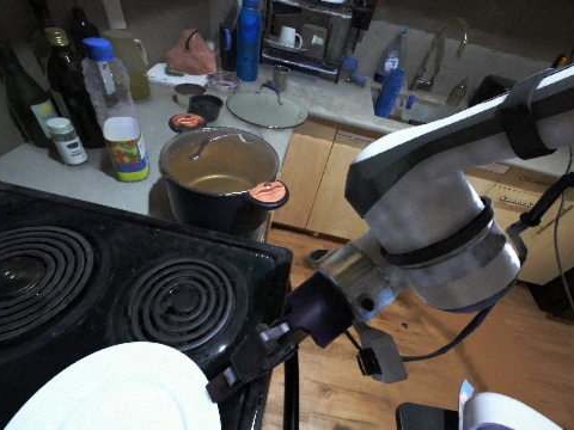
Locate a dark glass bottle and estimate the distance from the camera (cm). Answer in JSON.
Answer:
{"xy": [28, 99], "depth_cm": 58.9}

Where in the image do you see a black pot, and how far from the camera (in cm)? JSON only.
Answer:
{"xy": [201, 212], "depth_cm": 49.3}

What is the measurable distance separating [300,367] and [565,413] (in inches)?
51.22

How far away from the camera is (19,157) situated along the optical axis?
0.634 metres

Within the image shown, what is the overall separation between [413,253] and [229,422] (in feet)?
0.974

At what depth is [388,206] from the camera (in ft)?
0.725

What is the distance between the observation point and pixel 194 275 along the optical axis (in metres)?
0.437

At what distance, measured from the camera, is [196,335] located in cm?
37.4

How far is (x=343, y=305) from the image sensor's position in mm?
290

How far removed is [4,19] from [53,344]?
674mm

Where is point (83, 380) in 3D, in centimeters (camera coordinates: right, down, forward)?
(-23.2, 18.9, 31.1)

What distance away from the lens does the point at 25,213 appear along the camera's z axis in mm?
481

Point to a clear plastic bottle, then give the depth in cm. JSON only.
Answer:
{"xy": [121, 122], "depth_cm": 52.9}

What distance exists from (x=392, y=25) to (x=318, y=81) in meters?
0.491

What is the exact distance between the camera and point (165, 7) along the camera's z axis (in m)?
1.075

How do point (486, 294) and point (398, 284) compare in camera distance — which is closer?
point (486, 294)

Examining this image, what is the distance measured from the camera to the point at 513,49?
132.7cm

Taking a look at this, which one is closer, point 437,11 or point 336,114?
point 336,114

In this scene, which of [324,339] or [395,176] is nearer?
[395,176]

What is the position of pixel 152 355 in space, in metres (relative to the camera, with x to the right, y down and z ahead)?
(-0.161, 0.169, 0.326)
